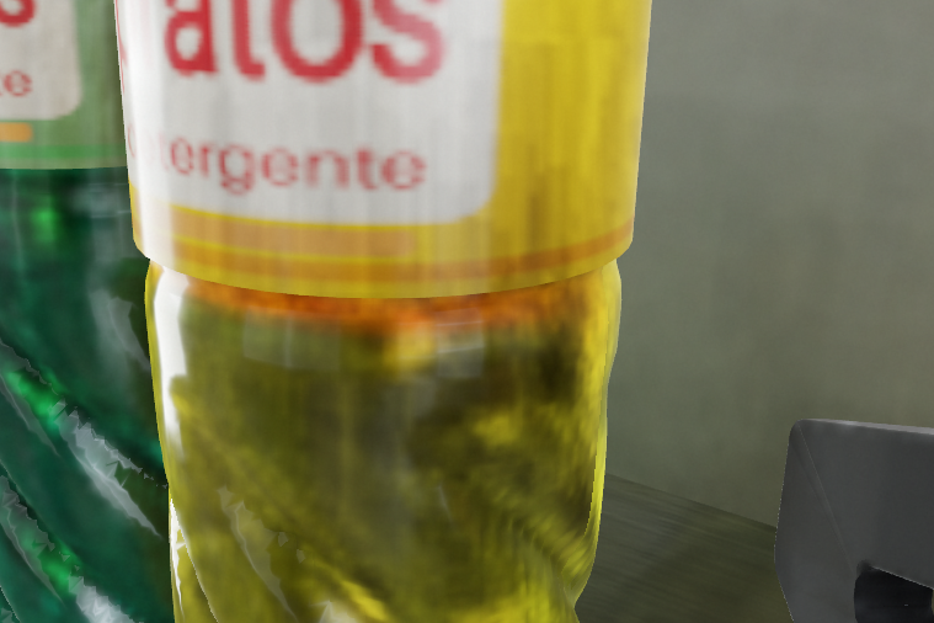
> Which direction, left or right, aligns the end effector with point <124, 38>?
left
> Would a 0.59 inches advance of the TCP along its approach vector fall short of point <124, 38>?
yes
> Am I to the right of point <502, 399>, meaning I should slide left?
no
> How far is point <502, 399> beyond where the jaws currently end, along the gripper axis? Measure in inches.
0.8
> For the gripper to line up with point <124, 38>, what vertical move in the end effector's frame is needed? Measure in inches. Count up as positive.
1.5
